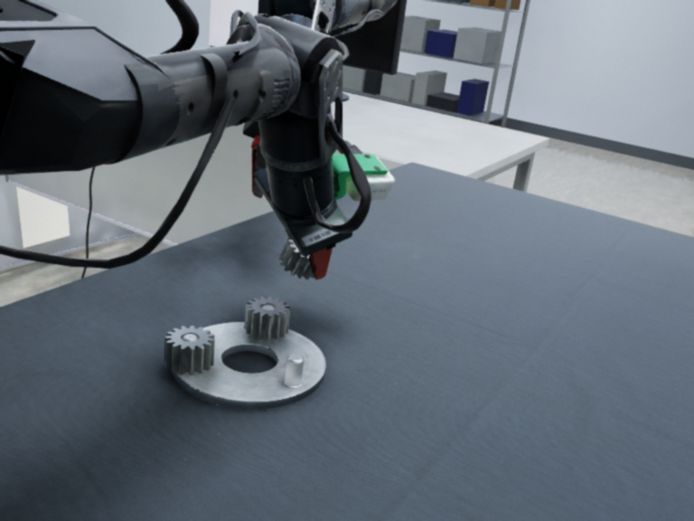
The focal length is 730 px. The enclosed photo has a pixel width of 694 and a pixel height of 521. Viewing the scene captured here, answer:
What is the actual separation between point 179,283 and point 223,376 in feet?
0.67

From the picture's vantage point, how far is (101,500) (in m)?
0.48

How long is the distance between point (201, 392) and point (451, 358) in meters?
0.25

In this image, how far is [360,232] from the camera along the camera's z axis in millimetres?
1010

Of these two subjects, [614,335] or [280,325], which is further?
[614,335]

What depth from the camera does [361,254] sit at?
3.073 ft

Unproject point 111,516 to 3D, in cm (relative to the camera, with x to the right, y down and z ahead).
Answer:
(-15.2, 16.5, 47.1)

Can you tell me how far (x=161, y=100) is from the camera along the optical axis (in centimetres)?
38.5

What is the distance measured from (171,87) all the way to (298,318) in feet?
1.30

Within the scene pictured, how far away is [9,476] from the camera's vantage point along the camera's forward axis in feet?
1.62

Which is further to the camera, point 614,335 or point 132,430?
point 614,335

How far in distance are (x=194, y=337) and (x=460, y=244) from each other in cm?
49.0

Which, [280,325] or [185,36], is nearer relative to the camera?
[185,36]

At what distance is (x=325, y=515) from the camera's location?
494 mm

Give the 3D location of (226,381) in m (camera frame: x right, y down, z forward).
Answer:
(-0.102, 0.102, 0.616)

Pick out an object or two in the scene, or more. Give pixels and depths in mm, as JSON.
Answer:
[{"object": "gear", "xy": [273, 324], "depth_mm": 686}, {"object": "silver plate", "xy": [301, 378], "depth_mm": 621}]

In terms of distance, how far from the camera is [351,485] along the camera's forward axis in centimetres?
52.5

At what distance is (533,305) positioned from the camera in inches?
33.56
